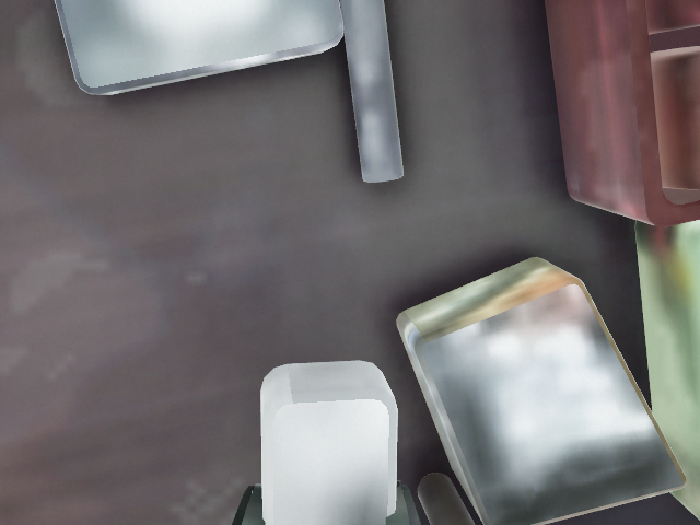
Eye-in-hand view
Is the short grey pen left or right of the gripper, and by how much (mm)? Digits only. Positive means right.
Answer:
8
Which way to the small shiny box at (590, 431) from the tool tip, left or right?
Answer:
right
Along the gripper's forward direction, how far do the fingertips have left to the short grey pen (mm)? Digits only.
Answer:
93
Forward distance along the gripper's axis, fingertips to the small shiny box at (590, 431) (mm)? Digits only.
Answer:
40
